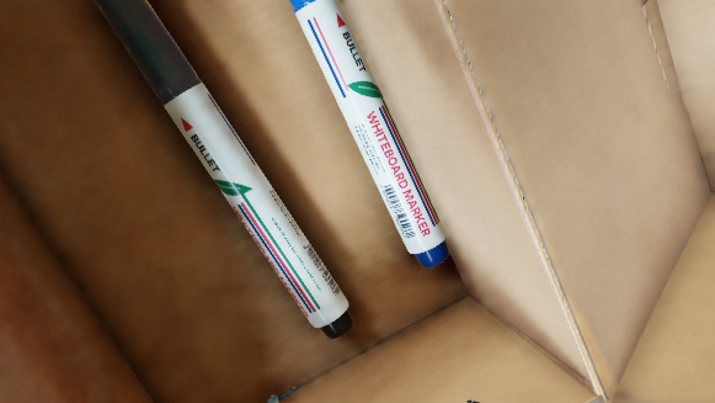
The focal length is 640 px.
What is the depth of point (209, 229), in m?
0.235
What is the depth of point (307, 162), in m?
0.237
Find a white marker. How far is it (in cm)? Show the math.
Position in the image: (394, 165)
Endpoints: (314, 1), (439, 264)
Size in pixels = √((439 − 314)² + (264 − 1)²) = 291 px
Actual size ≈ 10.0 cm
Distance = focal length × actual size ÷ size in pixels = 640 × 10.0 ÷ 291 = 22.0 cm
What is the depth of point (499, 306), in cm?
22.7
